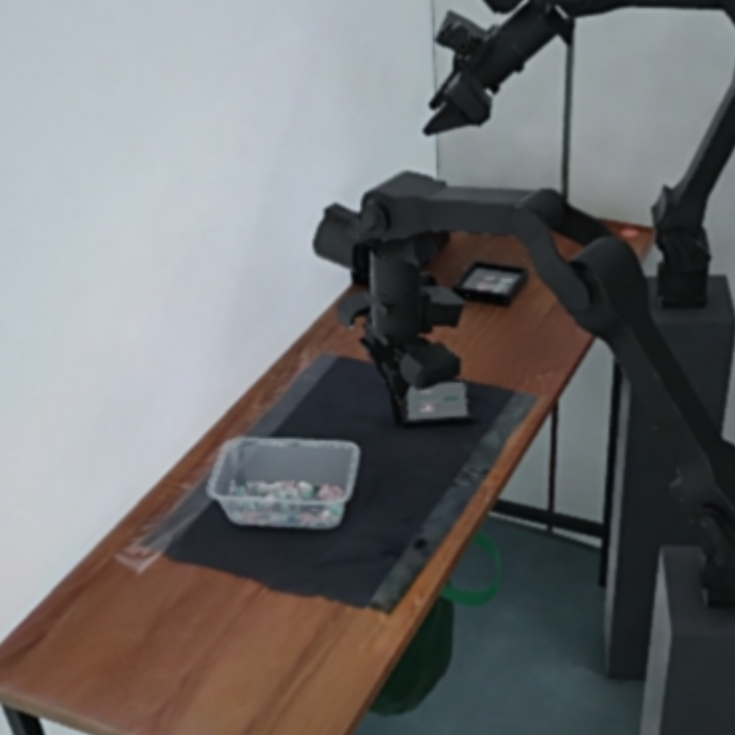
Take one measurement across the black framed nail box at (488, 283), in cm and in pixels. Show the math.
Physical span: about 9.7 cm
Edge pixels: (459, 279), (522, 288)
Span in pixels = sqrt((522 - 459)^2 + (288 - 279)^2) = 64 px
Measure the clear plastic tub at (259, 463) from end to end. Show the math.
Physical span: about 17.1 cm
Edge pixels: (210, 478), (354, 486)
Span in pixels = sqrt((354 - 210)^2 + (486 - 478)^2) = 144 px
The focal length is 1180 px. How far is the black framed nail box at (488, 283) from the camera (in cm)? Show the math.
Distance = focal length * physical span / span in pixels = 1180 * 9.7 / 64 = 178.8 cm
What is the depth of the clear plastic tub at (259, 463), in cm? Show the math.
Distance = focal length * physical span / span in pixels = 1180 * 17.1 / 144 = 140.1 cm
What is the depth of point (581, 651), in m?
2.207
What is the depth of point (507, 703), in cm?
212.6
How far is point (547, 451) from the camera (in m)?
2.297
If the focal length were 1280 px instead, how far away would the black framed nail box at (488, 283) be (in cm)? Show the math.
Distance = focal length * physical span / span in pixels = 1280 * 9.7 / 64 = 194.0 cm
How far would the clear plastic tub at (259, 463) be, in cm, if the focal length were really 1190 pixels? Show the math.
Distance = focal length * physical span / span in pixels = 1190 * 17.1 / 144 = 141.3 cm
